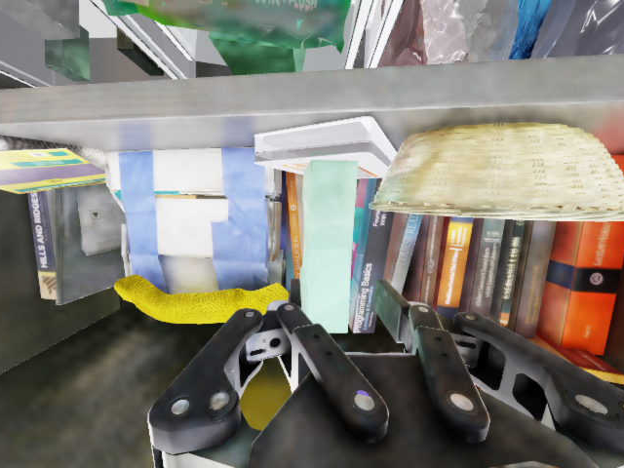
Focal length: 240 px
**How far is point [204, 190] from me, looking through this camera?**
25.4 cm

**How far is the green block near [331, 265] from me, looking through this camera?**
20.0 cm

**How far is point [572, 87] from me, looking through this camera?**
15.2 cm

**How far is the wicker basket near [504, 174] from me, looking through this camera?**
16.2 cm

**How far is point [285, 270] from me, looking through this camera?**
31.0 cm

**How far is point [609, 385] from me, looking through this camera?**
8.2 cm

